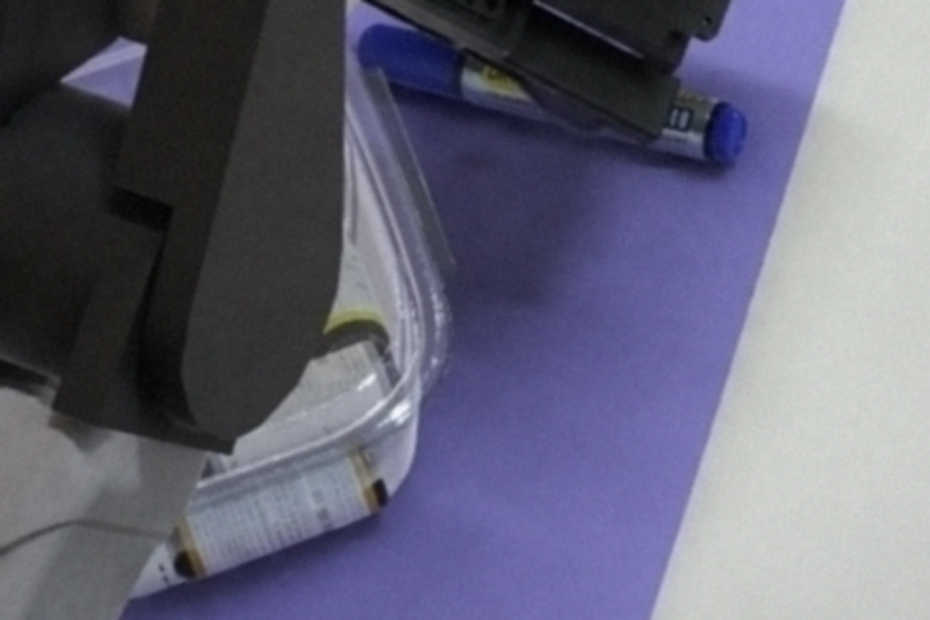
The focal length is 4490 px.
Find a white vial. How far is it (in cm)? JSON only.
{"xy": [334, 512], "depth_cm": 129.2}
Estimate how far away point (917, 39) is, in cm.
140.2
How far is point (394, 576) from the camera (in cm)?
129.6
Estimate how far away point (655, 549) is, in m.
1.289
